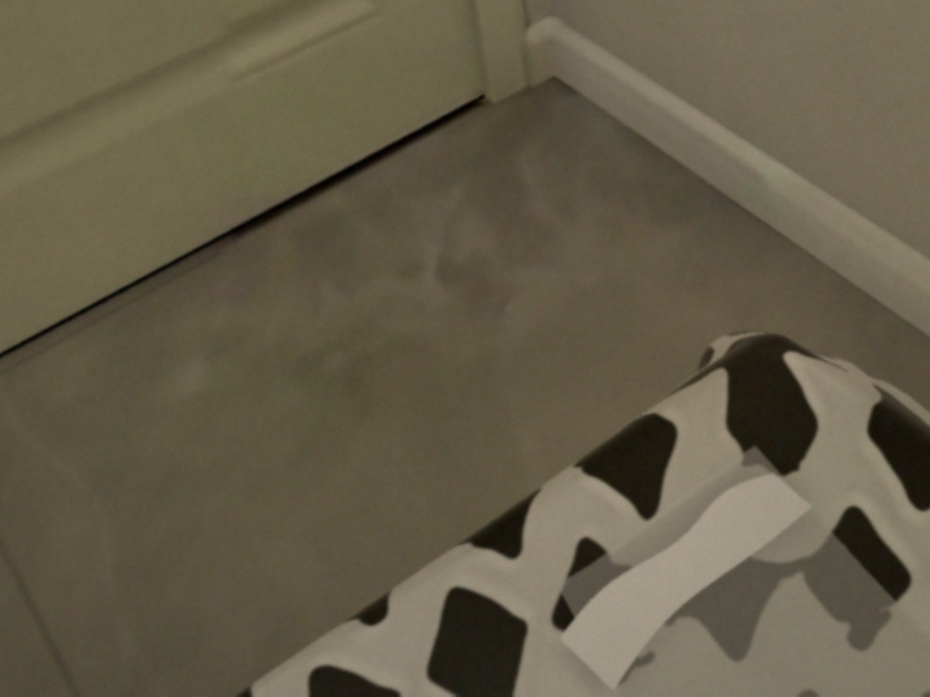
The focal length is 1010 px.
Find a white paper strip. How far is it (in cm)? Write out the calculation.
Position in the image: (627, 626)
Edge pixels: (583, 661), (780, 480)
Size in the image = √((780 - 583)² + (661 - 480)²) = 268 px
Actual size ≈ 8.3 cm
Distance from the camera = focal length · actual size / size in the image = 1010 · 8.3 / 268 = 31.3 cm
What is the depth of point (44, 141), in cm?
97.4
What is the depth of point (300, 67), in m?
1.10
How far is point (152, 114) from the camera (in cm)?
102.5
